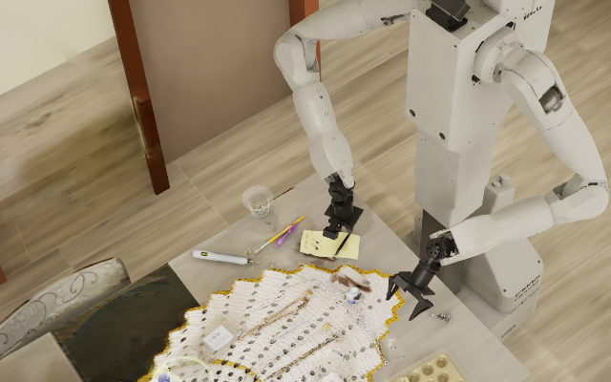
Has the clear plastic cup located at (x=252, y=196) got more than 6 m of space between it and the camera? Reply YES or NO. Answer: NO
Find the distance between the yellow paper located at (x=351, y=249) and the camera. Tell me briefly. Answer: It's about 3.35 m away.
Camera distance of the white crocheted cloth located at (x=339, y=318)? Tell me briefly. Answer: 3.20 m from the camera.
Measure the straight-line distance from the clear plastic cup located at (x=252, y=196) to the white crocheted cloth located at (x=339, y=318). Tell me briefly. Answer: Close to 0.52 m.
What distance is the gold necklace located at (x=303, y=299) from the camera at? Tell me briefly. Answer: The gold necklace located at (x=303, y=299) sits about 3.23 m away.
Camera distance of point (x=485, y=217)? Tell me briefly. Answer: About 2.97 m from the camera.
